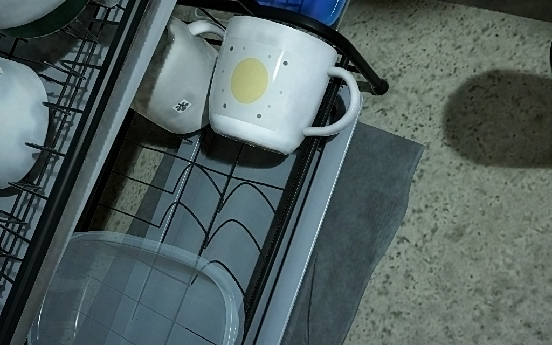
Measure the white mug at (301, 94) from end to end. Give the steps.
True span ≈ 12.9 cm
Edges: (214, 70), (358, 111)
Span in the image = √((358 − 214)² + (111 − 70)²) = 150 px
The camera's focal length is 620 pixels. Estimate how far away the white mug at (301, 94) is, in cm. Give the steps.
Depth = focal length × true span ÷ span in the image = 620 × 12.9 ÷ 150 = 53.3 cm
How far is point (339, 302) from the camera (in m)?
0.591
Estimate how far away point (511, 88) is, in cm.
56.7
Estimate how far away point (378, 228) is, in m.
0.591
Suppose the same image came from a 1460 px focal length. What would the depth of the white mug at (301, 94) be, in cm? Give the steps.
Depth = focal length × true span ÷ span in the image = 1460 × 12.9 ÷ 150 = 125.6 cm
